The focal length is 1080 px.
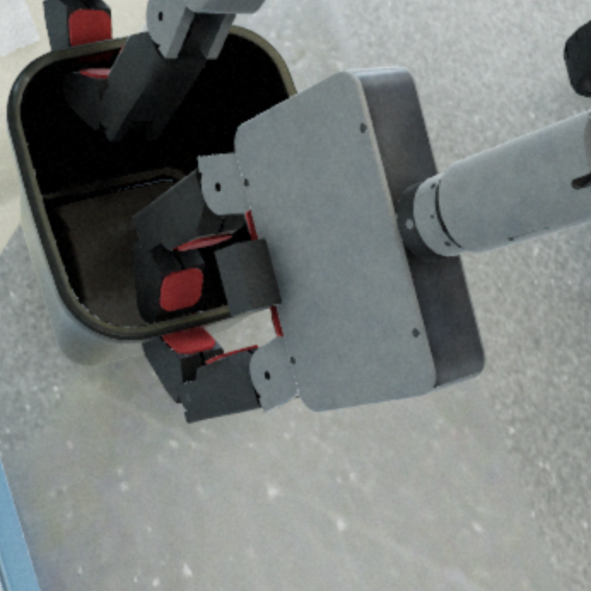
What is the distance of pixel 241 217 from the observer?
72.0 cm

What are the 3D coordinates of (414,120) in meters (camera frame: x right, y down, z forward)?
(0.063, -0.093, 0.586)

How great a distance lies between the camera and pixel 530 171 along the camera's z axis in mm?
491

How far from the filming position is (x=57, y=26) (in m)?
0.805

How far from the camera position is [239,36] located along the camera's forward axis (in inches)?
32.81

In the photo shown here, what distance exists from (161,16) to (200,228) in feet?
0.447

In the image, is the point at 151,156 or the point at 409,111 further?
the point at 151,156

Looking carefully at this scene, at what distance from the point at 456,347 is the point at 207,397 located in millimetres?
213

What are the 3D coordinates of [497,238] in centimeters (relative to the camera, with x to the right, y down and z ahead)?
(9.7, -2.7, 52.3)

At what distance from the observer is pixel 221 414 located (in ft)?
2.355

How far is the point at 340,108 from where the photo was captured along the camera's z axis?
57.7 cm

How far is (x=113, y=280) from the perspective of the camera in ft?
3.250

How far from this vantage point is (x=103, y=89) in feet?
2.546

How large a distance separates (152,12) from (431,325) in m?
0.291

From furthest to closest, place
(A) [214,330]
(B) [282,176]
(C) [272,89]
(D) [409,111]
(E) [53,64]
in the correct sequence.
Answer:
1. (A) [214,330]
2. (C) [272,89]
3. (E) [53,64]
4. (B) [282,176]
5. (D) [409,111]

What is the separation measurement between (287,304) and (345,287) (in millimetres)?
53

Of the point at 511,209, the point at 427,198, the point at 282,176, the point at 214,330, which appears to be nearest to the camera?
the point at 511,209

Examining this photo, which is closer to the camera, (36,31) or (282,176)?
(282,176)

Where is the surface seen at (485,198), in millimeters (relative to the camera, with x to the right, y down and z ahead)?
(89, -45, 512)

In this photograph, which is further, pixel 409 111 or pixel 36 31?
pixel 36 31

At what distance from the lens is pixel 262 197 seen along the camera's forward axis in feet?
2.099

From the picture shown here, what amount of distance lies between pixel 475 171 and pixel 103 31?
0.394m

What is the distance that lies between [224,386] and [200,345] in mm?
61
